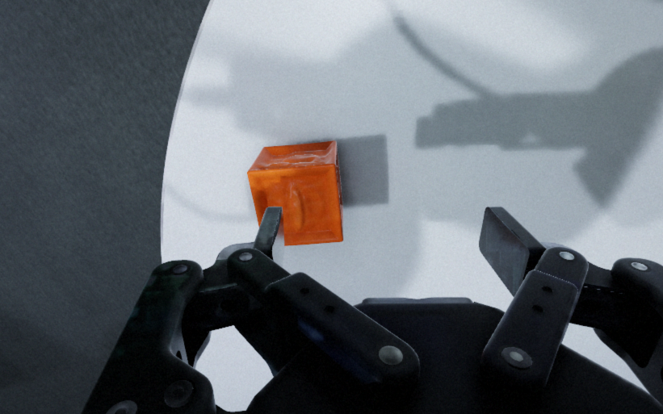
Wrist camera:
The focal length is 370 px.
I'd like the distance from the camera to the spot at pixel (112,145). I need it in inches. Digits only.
41.5
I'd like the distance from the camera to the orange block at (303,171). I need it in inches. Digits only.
8.8
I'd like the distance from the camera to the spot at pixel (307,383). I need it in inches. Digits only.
3.0
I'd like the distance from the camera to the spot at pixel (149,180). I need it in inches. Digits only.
43.3
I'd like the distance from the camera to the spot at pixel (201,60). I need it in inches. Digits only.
9.7
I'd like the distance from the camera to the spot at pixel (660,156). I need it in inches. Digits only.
10.6
